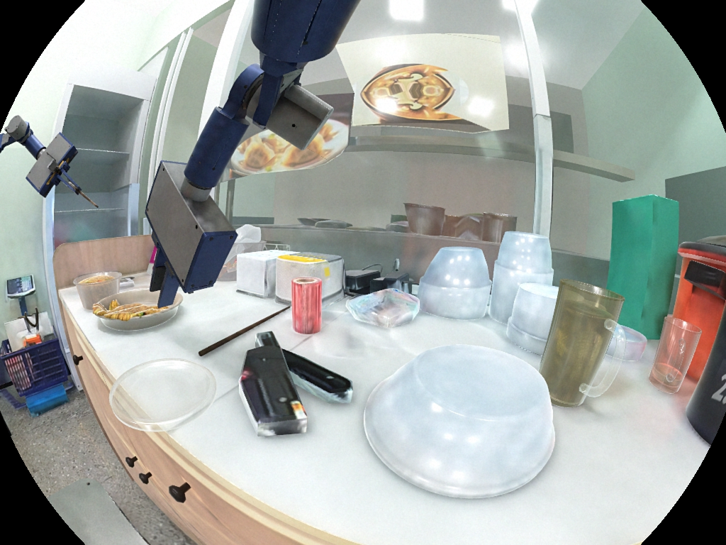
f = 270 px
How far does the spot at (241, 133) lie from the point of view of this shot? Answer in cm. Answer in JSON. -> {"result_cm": 22.5}
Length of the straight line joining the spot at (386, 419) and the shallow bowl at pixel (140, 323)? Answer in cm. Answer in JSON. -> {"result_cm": 40.2}
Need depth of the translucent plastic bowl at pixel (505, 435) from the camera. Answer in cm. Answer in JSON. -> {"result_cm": 14.7}
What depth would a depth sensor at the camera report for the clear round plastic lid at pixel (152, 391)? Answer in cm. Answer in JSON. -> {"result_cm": 20.2}
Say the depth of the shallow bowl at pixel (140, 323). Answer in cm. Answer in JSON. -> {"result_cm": 32.4}
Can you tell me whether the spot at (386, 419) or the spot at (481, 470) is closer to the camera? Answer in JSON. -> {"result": "spot at (481, 470)"}
